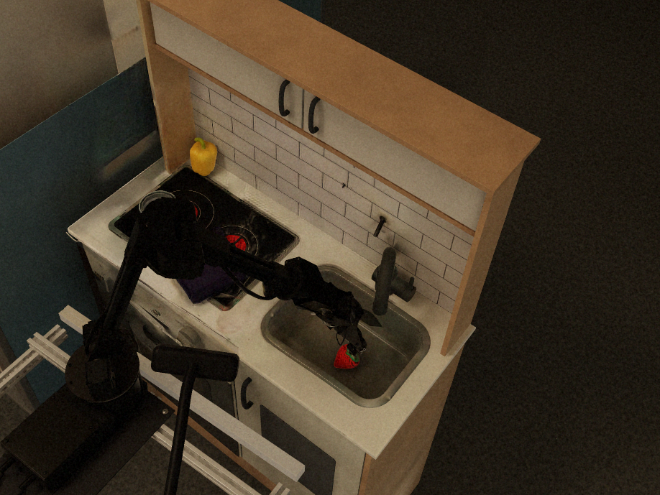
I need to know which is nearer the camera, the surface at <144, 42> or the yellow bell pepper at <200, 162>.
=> the surface at <144, 42>
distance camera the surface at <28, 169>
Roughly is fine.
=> 1.4 metres
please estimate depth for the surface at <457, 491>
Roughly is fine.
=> 1.8 metres
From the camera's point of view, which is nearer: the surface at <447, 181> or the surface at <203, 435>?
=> the surface at <447, 181>
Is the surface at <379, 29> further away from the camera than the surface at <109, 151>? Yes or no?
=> yes
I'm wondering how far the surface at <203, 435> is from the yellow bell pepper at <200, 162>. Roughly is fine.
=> 0.7 metres
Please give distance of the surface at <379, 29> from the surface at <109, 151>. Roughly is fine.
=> 1.5 metres
